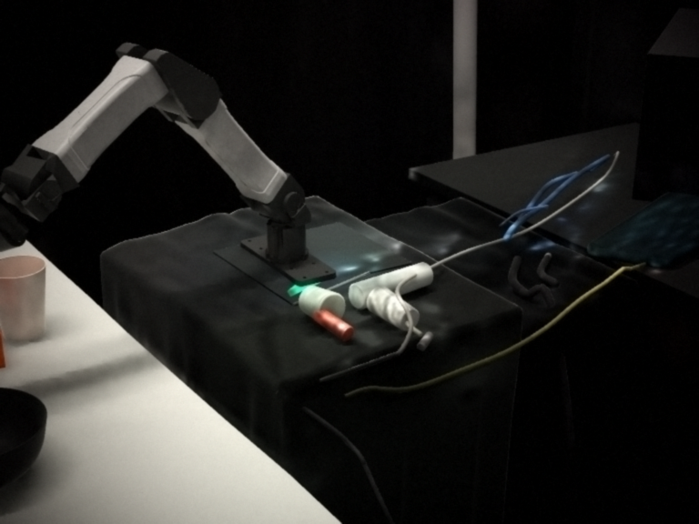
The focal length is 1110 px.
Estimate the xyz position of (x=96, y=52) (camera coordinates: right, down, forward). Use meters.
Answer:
(-0.528, -0.439, 2.327)

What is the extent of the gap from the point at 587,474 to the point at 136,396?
85.9 centimetres

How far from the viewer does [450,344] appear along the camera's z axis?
1577 mm

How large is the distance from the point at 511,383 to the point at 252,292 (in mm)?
417

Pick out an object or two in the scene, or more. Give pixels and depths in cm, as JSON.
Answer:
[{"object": "short white cylinder", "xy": [331, 306], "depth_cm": 156.8}, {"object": "yellow cable", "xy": [477, 363], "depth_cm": 156.4}]

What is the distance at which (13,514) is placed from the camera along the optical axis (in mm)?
1245

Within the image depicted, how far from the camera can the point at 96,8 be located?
229.3cm

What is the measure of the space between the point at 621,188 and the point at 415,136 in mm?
662

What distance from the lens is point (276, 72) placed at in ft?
8.46

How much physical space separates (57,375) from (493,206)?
1053 mm

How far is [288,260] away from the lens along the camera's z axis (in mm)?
1757

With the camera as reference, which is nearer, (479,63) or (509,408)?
(509,408)

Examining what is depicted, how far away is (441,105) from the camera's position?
114.29 inches

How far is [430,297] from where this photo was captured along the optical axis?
1.68 meters

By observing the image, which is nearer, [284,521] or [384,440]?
[284,521]

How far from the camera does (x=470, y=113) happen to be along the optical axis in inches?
110.67

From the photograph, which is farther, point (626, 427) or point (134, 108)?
point (626, 427)

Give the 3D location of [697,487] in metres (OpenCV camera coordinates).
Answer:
(0.630, 0.408, 2.014)
